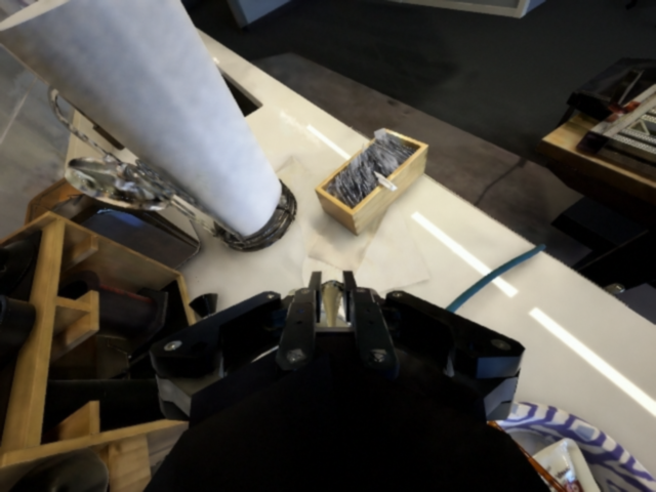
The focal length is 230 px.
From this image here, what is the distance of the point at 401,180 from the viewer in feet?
1.203

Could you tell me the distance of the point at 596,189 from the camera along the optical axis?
490 mm

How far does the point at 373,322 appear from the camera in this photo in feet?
0.285

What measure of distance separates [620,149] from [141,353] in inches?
36.64

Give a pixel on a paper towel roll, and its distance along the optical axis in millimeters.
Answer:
(88, 60), 175 millimeters

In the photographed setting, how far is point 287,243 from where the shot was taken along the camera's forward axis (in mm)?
407

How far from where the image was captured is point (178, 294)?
395 millimetres

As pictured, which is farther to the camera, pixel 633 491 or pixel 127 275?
pixel 127 275

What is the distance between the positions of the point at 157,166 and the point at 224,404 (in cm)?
29.7

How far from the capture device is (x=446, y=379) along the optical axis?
7.0 centimetres

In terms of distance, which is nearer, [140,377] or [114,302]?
[114,302]

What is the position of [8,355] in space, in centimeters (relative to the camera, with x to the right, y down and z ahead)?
(-24.3, 8.3, 17.2)

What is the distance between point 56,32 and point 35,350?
23.5cm

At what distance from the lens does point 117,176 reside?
349 mm

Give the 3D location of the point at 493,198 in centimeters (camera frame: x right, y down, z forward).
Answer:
(95.1, -27.4, 130.1)

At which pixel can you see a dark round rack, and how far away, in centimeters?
(227, 237), 40.6 centimeters

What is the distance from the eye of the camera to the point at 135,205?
0.338 metres

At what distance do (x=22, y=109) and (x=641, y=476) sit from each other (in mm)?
1175

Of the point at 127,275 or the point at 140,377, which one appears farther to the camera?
the point at 127,275
